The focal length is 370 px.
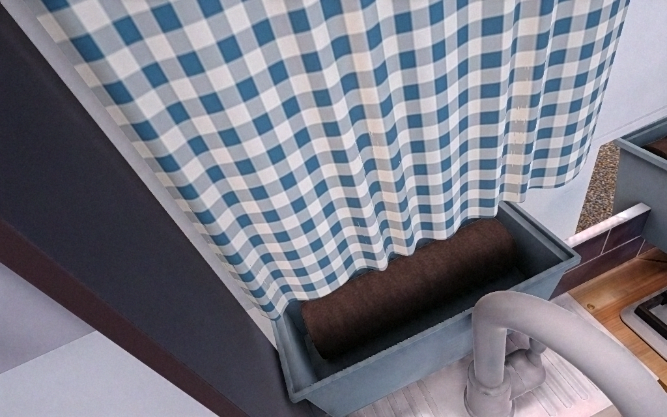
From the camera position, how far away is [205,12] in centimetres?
14.1

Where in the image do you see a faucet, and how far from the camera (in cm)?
(611, 362), 18.0 cm

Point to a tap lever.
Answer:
(535, 369)

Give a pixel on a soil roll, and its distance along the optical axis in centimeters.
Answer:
(380,306), 32.9 centimeters

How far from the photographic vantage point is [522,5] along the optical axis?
19.1cm

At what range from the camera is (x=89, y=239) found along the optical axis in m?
0.121

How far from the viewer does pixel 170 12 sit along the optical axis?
137 mm

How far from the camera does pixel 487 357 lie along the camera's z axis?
283 mm

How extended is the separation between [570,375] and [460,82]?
1.143ft

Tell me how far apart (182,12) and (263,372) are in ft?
0.710

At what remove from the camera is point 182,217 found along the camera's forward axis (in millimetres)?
203

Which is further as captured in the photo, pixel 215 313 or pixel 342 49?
pixel 215 313

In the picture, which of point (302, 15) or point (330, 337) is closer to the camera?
point (302, 15)

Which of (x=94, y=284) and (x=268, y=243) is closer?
(x=94, y=284)

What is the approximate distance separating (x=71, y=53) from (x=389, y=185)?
0.166 meters

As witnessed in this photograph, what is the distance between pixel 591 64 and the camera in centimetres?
22.2

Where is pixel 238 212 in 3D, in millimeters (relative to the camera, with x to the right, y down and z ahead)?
(-54, 2, 208)

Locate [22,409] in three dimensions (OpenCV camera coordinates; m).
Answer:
(-0.178, 0.115, 0.210)

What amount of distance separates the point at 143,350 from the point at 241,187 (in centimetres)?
9.1

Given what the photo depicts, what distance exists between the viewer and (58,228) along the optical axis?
0.109 metres
